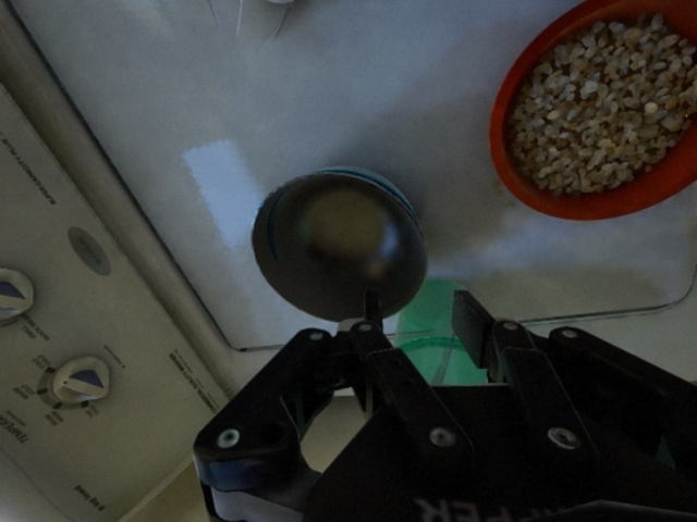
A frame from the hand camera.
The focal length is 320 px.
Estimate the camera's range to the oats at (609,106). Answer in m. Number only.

0.174

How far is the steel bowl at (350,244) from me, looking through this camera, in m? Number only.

0.261

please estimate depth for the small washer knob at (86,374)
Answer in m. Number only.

0.282

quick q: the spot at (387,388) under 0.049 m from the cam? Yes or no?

no

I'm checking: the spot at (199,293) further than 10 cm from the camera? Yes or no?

yes

